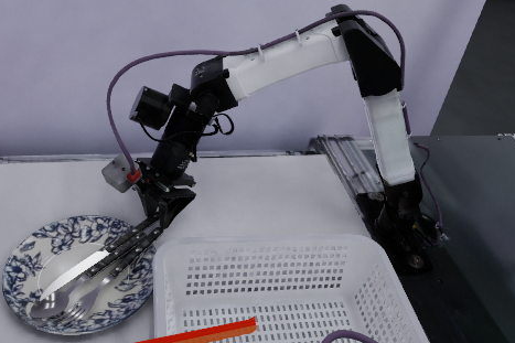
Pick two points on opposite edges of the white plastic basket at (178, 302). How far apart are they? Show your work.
Real size ≈ 35.3 cm
Opposite edges: (153, 301), (408, 301)
Size in the image = 408 - 153 = 255 px
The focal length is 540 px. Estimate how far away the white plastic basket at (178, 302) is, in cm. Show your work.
Distance from the camera = focal length * real size / size in the image = 540 * 35.3 / 255 = 74.8 cm
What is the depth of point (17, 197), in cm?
92.9
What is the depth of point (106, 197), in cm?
96.9
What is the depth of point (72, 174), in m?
1.00
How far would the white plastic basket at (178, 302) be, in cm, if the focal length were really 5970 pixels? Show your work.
Distance from the camera = focal length * real size / size in the image = 5970 * 35.3 / 255 = 826.4 cm
